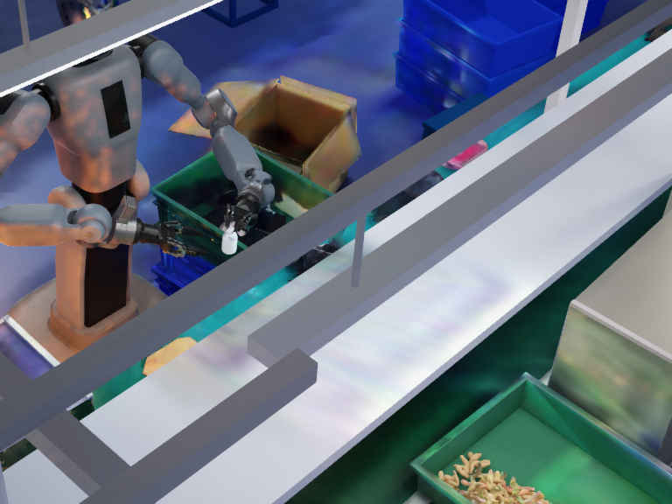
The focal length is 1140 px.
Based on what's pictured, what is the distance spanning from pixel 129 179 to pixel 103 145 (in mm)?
271

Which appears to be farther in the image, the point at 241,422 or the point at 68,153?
the point at 68,153

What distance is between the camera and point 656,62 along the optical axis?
79.77 inches

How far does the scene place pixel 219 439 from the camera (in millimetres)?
1113

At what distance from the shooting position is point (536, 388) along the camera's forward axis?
280.0cm

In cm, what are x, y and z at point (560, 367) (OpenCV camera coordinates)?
(53.6, 27.7, 273.5)

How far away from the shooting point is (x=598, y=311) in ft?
8.522

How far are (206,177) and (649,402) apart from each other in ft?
6.332

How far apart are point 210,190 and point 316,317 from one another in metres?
2.628

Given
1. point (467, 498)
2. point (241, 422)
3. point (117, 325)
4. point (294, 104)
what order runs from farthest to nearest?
point (294, 104) > point (117, 325) > point (467, 498) > point (241, 422)

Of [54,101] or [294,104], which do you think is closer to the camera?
[54,101]

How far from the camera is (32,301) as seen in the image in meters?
3.747

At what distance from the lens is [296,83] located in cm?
466.8

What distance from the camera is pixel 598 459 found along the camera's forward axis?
8.999 ft

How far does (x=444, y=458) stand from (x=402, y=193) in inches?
39.60

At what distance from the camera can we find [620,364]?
8.526 feet

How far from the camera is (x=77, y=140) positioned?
2.985 metres

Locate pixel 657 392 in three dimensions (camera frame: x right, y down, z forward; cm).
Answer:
(72.0, 31.5, 256.5)

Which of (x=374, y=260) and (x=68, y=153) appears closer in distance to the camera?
(x=374, y=260)

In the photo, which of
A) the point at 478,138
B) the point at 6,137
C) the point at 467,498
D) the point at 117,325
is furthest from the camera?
the point at 117,325

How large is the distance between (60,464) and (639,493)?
6.109 ft

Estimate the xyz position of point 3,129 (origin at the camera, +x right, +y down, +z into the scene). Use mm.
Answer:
(-823, -304, 2830)

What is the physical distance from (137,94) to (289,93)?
1657mm
